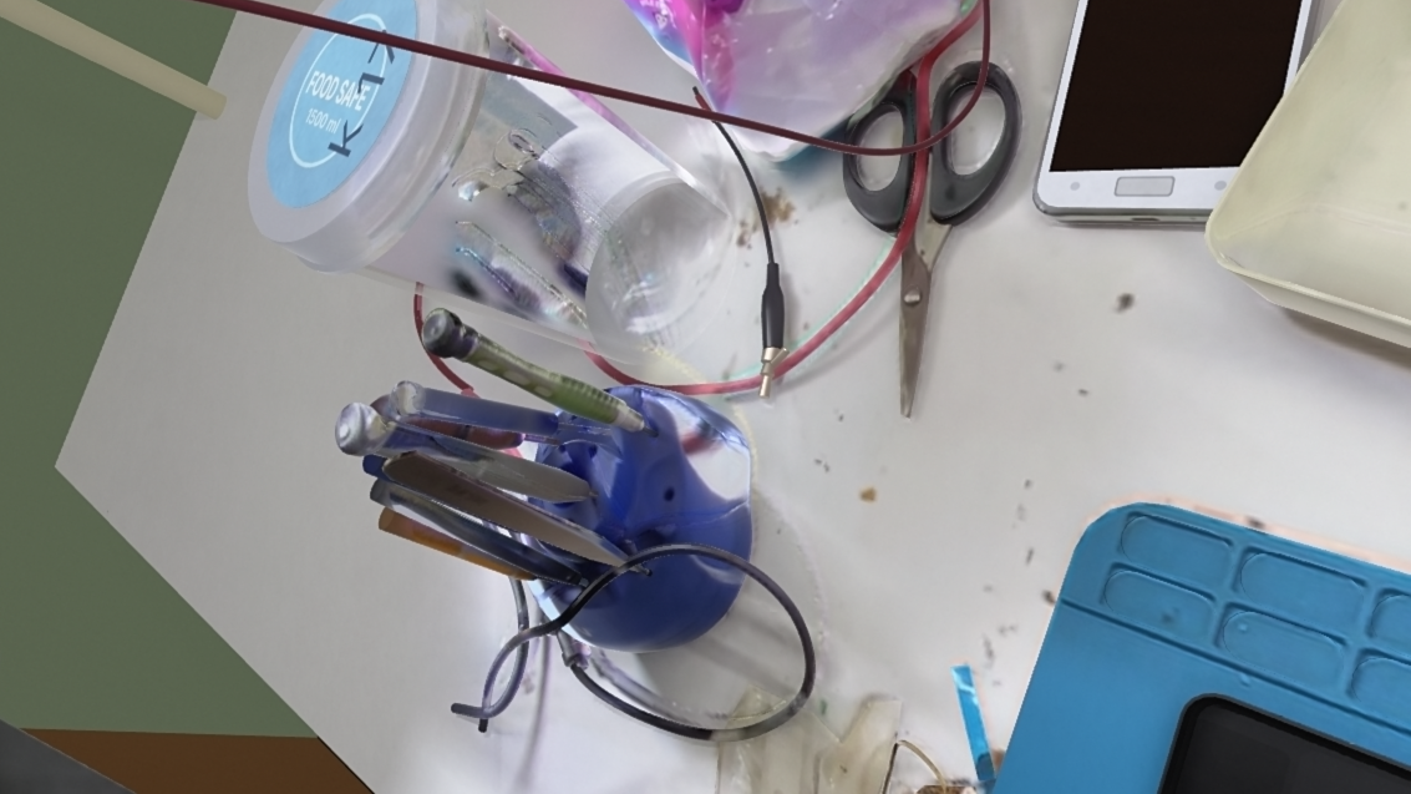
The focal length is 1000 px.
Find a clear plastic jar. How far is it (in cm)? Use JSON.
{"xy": [528, 232], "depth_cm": 33.2}
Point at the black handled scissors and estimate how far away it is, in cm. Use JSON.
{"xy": [976, 188], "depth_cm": 33.7}
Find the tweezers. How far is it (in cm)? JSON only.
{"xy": [427, 468], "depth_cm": 24.7}
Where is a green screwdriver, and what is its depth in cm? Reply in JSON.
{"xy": [607, 410], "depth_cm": 32.9}
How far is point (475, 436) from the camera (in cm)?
34.3
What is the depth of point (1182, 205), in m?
0.288
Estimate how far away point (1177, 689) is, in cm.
25.9
